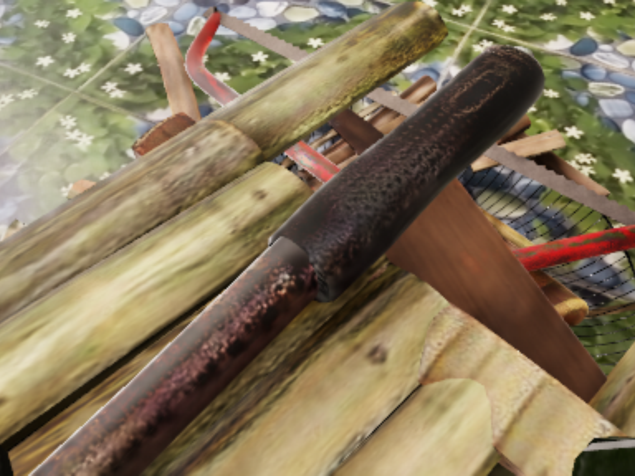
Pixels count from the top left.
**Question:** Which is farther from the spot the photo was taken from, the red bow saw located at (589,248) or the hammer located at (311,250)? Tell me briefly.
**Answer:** The red bow saw, it's more distant.

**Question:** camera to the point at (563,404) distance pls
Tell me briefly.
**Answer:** It's about 16.5 cm away.

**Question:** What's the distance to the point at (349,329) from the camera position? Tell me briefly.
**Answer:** It's about 17.8 cm away.

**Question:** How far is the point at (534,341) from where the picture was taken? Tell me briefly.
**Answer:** 21.1 cm.

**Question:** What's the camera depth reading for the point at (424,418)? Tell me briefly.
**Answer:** About 16.4 cm from the camera.

